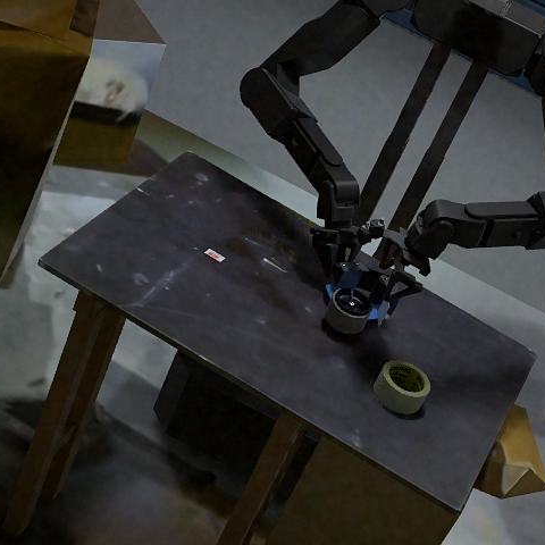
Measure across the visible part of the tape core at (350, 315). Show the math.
Actual span ≈ 8.2 cm
Opposite edges: (328, 305), (365, 323)
Span in the image = √((365 - 328)² + (323 - 305)²) = 41 px
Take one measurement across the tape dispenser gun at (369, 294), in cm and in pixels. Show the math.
Actual span ≈ 14.2 cm
Opposite edges: (333, 278), (396, 307)
Span in the image = √((396 - 333)² + (307 - 278)²) = 69 px
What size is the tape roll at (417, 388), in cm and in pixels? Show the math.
Actual span ≈ 9.9 cm
Opposite edges: (379, 374), (424, 399)
Span in the image = √((424 - 379)² + (399 - 374)²) = 51 px
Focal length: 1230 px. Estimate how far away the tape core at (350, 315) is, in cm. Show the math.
Distance = focal length · actual span / span in the image = 1230 · 8.2 / 41 = 246.0 cm
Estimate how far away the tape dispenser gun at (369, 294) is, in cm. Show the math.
Distance = focal length · actual span / span in the image = 1230 · 14.2 / 69 = 253.1 cm
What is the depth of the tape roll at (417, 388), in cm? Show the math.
Distance = focal length · actual span / span in the image = 1230 · 9.9 / 51 = 238.8 cm
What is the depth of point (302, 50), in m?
2.635
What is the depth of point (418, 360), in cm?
252.1
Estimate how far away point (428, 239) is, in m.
2.283
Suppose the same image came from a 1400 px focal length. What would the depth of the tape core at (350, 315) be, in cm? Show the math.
Distance = focal length · actual span / span in the image = 1400 · 8.2 / 41 = 280.0 cm
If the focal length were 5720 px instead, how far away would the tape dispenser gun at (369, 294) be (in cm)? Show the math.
Distance = focal length · actual span / span in the image = 5720 · 14.2 / 69 = 1177.2 cm
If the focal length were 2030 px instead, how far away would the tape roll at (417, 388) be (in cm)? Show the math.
Distance = focal length · actual span / span in the image = 2030 · 9.9 / 51 = 394.1 cm
